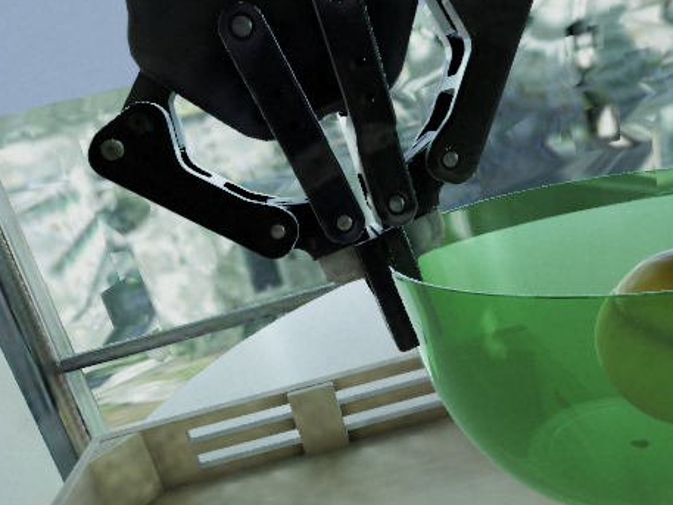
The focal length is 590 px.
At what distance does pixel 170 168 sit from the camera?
0.516ft

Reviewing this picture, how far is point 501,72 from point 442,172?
0.100 feet

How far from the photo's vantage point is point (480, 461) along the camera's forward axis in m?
0.34

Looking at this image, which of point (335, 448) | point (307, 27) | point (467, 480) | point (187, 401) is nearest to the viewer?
point (307, 27)

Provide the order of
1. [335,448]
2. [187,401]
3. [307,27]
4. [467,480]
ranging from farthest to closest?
[187,401] > [335,448] > [467,480] > [307,27]

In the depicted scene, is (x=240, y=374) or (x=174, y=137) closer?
(x=174, y=137)

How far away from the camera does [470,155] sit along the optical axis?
16.4 cm

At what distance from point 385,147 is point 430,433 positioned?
27.1cm

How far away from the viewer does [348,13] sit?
14.9cm

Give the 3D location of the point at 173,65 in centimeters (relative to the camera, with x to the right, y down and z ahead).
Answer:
(-4.2, -4.8, 15.4)

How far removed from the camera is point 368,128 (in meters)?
0.16

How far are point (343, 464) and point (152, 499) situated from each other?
133mm

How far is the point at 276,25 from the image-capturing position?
155 millimetres

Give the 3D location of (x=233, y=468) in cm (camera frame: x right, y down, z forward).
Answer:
(-7.0, 14.8, 39.8)

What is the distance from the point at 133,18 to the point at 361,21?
58 millimetres

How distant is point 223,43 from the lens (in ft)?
0.51

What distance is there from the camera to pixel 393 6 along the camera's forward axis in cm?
15.6

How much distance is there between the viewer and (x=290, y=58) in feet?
0.51

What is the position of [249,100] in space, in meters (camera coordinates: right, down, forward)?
(-0.023, -0.040, 0.158)

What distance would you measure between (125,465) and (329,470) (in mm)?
132

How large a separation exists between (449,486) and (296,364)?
0.25 meters

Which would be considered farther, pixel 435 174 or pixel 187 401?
pixel 187 401

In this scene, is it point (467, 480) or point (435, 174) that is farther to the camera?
point (467, 480)
